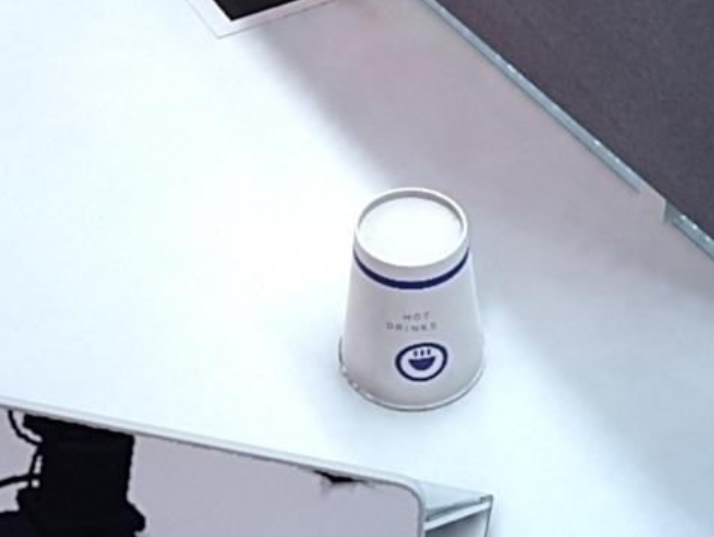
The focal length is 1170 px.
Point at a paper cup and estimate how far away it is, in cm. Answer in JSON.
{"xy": [411, 252], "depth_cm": 54.4}
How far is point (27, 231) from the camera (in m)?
0.688
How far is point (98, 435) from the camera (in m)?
0.316
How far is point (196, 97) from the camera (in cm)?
78.4
